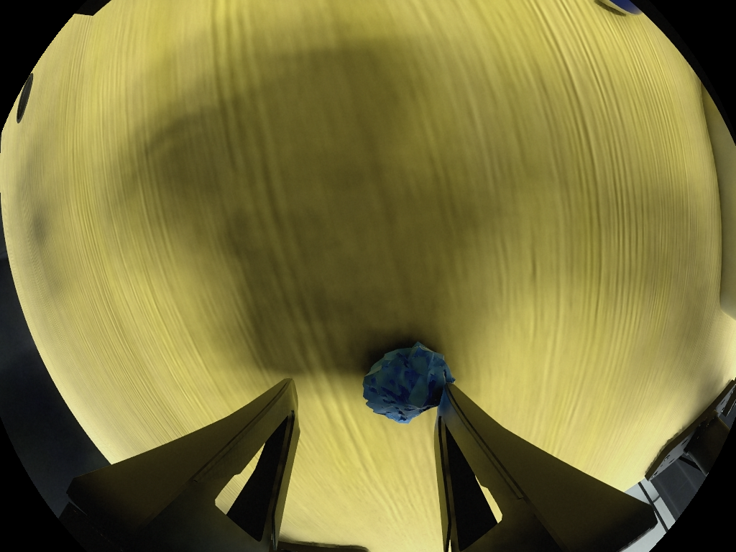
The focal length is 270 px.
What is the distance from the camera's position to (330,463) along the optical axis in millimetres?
125

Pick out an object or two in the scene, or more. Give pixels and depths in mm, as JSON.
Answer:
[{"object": "blue crumpled paper ball", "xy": [387, 390], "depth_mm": 88}]

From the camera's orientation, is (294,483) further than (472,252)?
Yes

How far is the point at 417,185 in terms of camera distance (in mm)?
83

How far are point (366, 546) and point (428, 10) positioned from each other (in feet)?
1.239

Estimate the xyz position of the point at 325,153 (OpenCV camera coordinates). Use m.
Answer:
(-0.014, -0.040, 0.082)

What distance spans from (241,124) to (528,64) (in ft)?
0.355

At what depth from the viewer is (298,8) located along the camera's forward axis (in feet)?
0.213

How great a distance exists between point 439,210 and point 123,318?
0.566 feet

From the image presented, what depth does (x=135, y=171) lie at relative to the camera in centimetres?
8.7

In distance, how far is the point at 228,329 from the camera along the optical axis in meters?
0.104

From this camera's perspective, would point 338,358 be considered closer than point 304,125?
No

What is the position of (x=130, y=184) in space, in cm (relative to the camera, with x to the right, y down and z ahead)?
(-11.3, -4.3, 8.8)

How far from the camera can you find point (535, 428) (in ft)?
0.362

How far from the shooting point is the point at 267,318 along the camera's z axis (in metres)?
0.101

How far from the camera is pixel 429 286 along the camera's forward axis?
0.092 metres

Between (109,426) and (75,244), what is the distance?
0.677ft

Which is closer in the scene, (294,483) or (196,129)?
(196,129)
